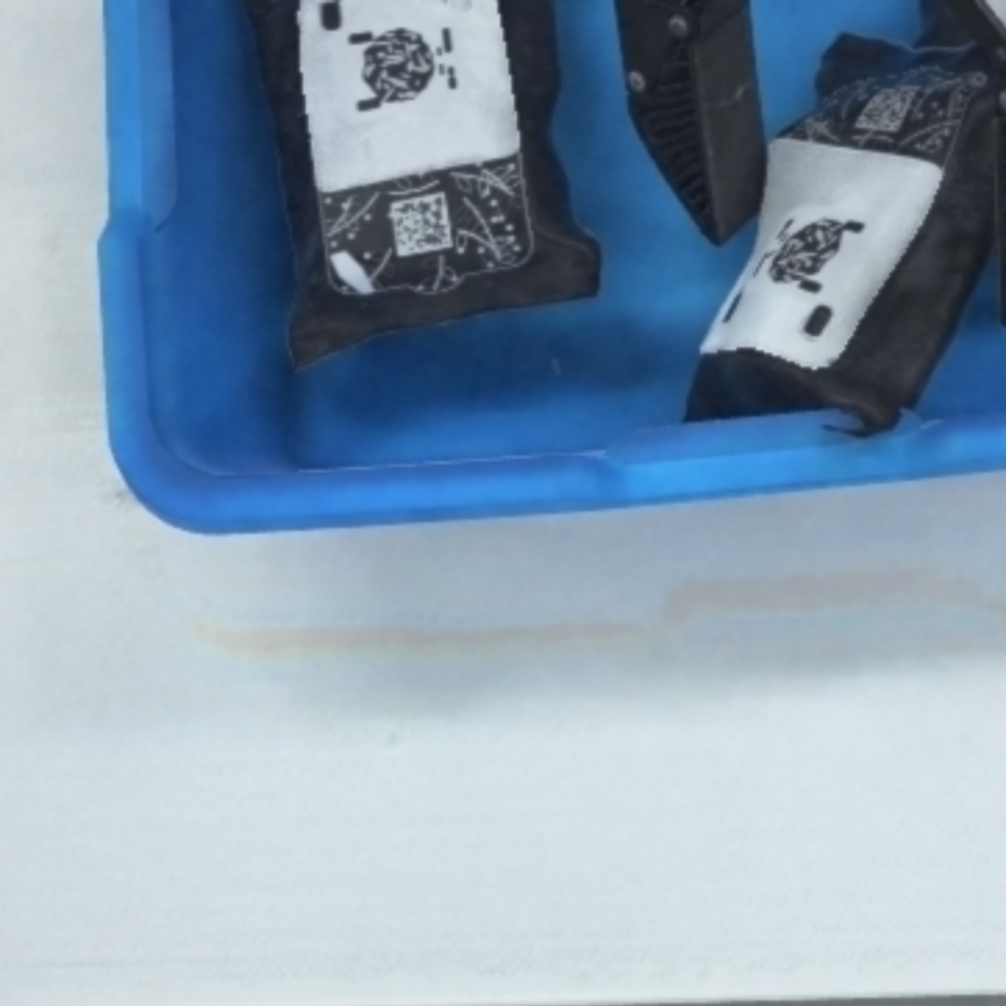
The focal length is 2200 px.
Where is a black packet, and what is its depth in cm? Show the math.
Pixel: (407, 126)
Opposite edges: (280, 184), (557, 150)
Apparent size = sqrt((557 - 280)^2 + (184 - 150)^2) = 279 px
Physical size: about 7.8 cm
Depth = focal length * physical size / apparent size = 2200 * 7.8 / 279 = 61.5 cm
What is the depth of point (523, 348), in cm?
61.5
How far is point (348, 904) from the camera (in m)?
0.59
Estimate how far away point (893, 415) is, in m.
0.53
